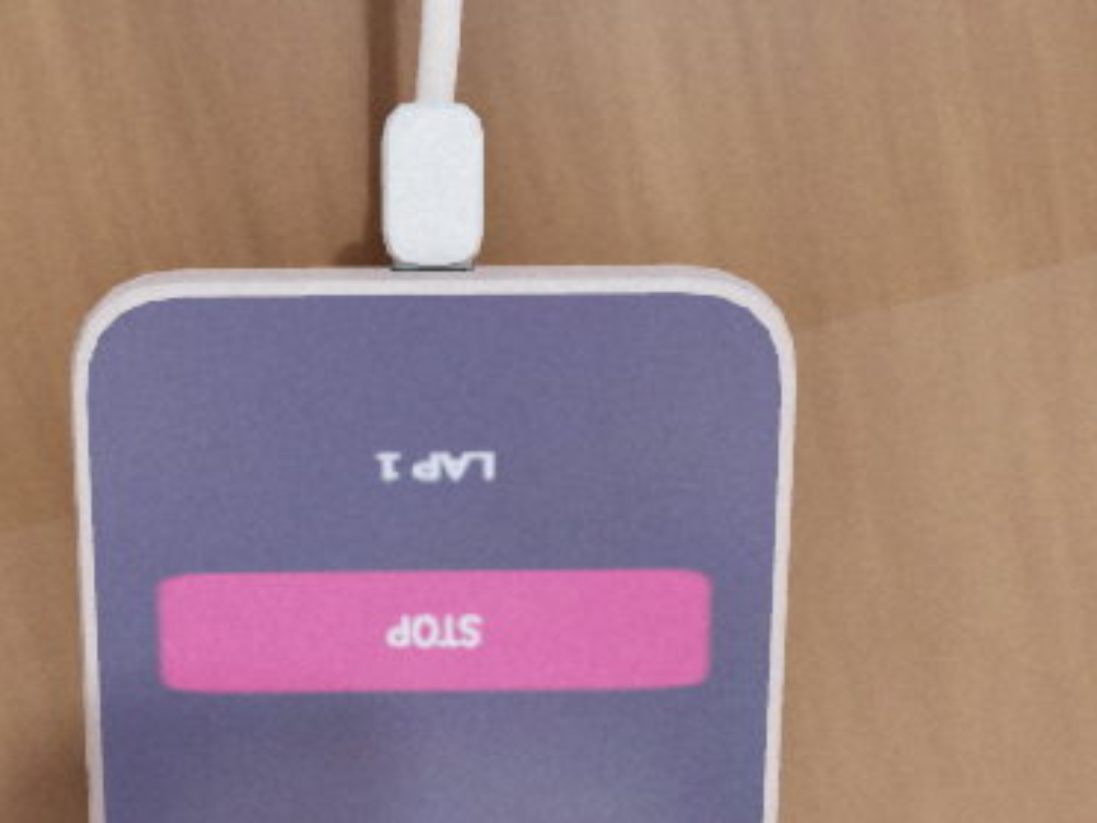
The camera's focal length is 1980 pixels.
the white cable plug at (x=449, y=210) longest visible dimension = 0.017 m
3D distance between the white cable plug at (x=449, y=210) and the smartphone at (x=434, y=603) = 0.041 m
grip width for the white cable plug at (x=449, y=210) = 0.010 m
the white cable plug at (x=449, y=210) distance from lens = 0.202 m
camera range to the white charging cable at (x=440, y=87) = 0.202 m
